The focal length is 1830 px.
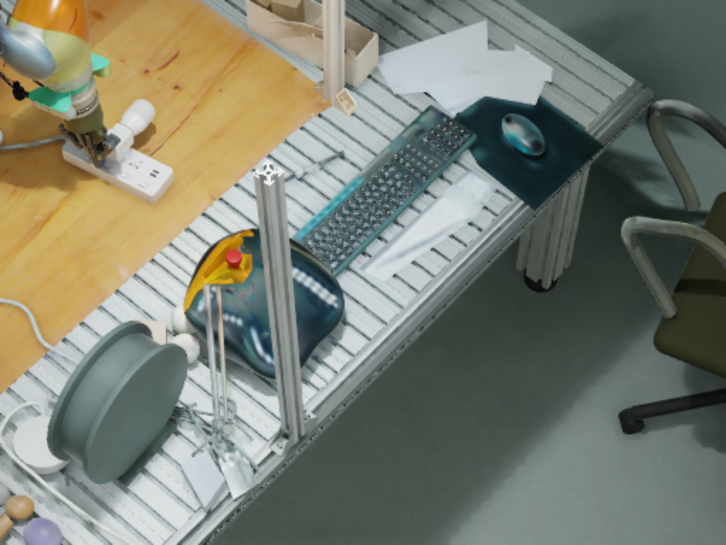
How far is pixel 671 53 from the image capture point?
460.2cm

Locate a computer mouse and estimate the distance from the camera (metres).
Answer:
[516,125], 3.489 metres

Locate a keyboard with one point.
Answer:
(427, 144)

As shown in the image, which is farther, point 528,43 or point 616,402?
point 616,402

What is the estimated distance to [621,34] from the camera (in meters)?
4.632

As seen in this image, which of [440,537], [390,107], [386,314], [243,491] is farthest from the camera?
[440,537]

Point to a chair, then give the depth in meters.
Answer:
(685,334), 3.637 meters

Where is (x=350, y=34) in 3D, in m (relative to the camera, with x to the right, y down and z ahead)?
(-0.024, -0.464, 3.588)

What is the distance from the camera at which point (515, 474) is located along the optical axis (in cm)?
396.5

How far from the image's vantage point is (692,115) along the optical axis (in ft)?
11.928

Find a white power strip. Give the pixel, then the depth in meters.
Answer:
[128,173], 3.422 meters

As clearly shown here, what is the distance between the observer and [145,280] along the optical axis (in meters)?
3.336

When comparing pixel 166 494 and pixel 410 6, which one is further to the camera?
pixel 410 6

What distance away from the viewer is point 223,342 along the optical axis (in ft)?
10.055

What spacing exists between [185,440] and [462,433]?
0.994 metres

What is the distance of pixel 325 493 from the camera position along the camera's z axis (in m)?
3.935

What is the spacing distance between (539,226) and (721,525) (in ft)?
2.454

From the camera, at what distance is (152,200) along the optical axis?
11.195ft

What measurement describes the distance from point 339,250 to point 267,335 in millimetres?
255

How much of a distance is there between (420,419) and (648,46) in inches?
47.90

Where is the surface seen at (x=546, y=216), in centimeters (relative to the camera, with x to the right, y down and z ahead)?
(39.5, -12.1, 395.0)
